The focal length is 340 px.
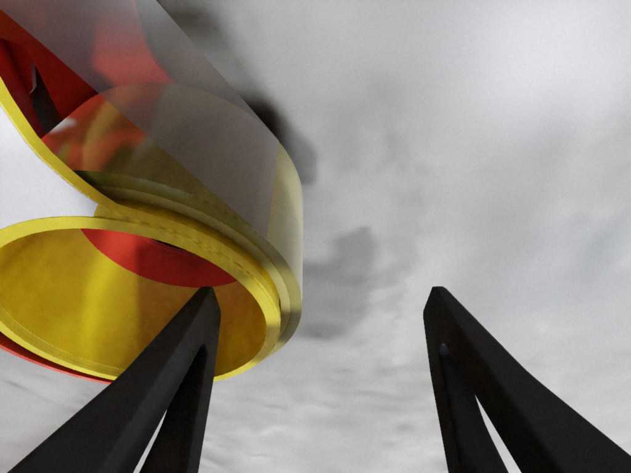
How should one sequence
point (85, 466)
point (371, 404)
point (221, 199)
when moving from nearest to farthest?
1. point (85, 466)
2. point (221, 199)
3. point (371, 404)

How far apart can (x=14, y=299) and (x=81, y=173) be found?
5.4 centimetres

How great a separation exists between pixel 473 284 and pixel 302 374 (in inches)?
5.30

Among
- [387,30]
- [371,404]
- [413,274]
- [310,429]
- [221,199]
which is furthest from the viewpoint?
[310,429]

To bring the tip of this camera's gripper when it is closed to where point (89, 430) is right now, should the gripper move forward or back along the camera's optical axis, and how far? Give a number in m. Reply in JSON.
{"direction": "back", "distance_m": 0.047}

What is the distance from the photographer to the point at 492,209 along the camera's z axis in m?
0.146

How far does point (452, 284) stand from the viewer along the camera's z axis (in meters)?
0.180

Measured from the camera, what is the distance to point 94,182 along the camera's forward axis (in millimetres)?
69

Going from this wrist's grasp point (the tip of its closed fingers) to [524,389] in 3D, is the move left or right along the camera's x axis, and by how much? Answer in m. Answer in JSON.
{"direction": "right", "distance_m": 0.035}

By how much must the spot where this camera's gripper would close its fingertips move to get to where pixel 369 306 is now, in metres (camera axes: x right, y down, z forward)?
(0.028, 0.021, 0.091)

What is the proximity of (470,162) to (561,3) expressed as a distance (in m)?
0.051

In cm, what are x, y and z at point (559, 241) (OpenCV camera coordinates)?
(11.3, 0.2, 16.0)

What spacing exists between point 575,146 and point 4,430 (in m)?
0.467

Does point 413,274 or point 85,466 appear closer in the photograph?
point 85,466

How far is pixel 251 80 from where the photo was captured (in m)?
0.108

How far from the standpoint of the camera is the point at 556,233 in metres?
0.156

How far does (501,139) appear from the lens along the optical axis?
4.88 inches

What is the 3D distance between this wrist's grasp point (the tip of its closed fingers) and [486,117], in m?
0.084

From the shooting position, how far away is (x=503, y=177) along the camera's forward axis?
0.135 metres

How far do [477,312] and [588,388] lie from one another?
16.2cm

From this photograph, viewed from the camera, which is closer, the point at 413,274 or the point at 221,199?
the point at 221,199

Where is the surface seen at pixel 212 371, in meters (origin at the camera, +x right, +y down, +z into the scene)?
(-0.029, 0.037, 0.096)

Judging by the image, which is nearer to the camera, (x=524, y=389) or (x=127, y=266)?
(x=524, y=389)

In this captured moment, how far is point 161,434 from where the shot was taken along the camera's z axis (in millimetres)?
83

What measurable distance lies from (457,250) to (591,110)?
73 mm

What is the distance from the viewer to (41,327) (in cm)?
10.2

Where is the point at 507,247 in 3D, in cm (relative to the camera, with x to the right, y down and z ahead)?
(9.0, 0.5, 16.2)
